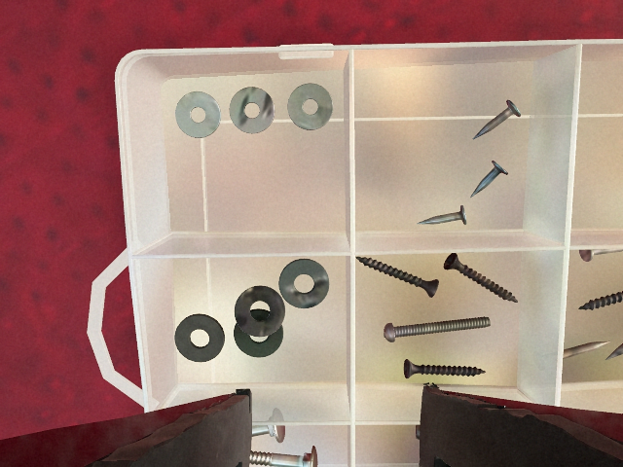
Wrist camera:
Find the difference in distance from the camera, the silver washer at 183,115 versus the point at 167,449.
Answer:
10.9 centimetres
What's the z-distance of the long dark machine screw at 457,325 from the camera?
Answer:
15.7 centimetres
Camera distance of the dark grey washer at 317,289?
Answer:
15.7 centimetres
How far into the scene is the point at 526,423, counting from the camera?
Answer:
4.6 centimetres
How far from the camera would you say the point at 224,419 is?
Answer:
6.2 centimetres
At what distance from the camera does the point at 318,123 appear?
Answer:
15.0 centimetres
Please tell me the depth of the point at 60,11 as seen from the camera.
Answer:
14.9 centimetres
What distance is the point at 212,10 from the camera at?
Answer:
14.9 centimetres
